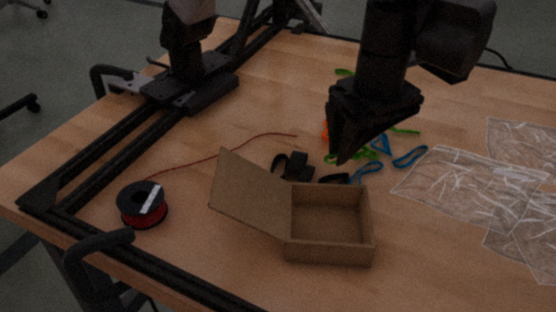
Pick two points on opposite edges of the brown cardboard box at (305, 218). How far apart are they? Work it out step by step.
Actual size ~ 20.5 cm
Opposite edges: (211, 192), (375, 237)
Apparent size = sqrt((375 - 211)**2 + (237 - 192)**2) = 170 px
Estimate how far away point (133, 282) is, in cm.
51.5
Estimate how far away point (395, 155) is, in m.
0.654
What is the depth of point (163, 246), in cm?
53.1
